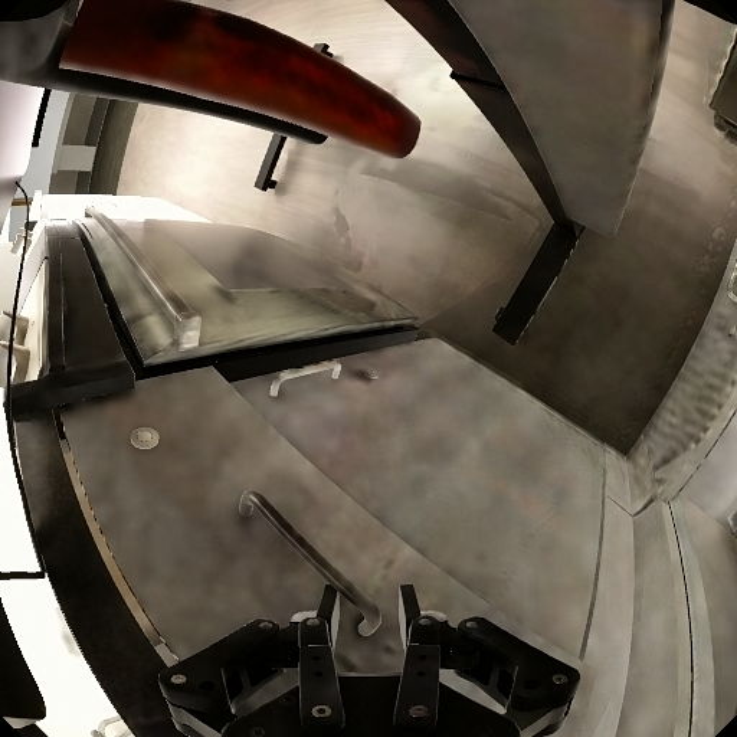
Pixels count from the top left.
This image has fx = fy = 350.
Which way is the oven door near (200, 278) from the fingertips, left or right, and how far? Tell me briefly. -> For the oven door near (200, 278): 22.9 centimeters to the left.
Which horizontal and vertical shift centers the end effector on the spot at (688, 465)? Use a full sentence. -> The move is 40.7 centimeters to the right and 2.1 centimeters up.
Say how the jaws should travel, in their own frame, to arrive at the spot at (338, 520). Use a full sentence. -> You'd move 2.0 centimeters to the left, 3.0 centimeters up and 6.1 centimeters forward.
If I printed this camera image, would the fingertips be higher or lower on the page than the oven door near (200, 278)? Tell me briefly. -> The fingertips are lower in the camera image.
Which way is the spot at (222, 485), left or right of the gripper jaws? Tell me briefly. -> left
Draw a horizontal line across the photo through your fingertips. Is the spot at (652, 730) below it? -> Yes.
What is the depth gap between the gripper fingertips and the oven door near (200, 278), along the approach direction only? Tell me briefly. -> 23.0 centimeters or so.
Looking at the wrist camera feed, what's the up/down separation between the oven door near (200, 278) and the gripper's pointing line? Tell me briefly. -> 28.4 centimeters up in the wrist view.
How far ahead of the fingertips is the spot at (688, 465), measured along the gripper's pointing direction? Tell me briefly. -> Approx. 13.8 centimeters.
